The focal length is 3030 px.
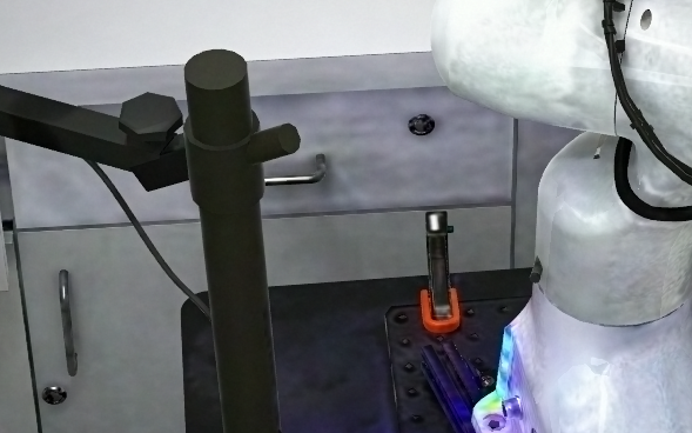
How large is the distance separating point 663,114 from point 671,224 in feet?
0.333

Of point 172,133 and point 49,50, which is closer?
point 172,133

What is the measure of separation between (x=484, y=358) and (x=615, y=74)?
1.422 ft

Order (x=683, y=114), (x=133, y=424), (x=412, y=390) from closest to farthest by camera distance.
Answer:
(x=683, y=114)
(x=412, y=390)
(x=133, y=424)

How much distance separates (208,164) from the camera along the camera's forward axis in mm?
1581

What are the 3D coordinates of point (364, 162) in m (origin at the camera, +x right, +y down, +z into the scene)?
(0.016, -0.045, 2.523)

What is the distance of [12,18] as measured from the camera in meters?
2.447

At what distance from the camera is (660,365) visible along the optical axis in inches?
79.51

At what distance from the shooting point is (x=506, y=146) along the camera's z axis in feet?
8.269

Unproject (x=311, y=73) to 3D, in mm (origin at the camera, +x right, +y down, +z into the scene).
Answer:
(-27, -114, 2417)

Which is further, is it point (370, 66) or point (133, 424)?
point (133, 424)

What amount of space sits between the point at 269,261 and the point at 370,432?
43.2 centimetres

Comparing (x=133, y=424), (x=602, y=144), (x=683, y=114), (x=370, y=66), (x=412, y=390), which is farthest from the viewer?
(x=133, y=424)

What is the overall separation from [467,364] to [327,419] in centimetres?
11.0

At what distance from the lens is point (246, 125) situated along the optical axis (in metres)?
1.576

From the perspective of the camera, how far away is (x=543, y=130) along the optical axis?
98.77 inches

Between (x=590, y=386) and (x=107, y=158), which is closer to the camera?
(x=107, y=158)

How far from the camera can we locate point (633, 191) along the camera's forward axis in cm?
192.4

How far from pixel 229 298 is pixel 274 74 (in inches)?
30.80

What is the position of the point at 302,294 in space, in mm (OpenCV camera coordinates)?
(-33, 59, 2290)

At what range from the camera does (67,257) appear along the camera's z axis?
101.39 inches

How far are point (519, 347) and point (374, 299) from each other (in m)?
0.243

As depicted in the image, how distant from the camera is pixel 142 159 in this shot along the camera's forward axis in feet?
5.343
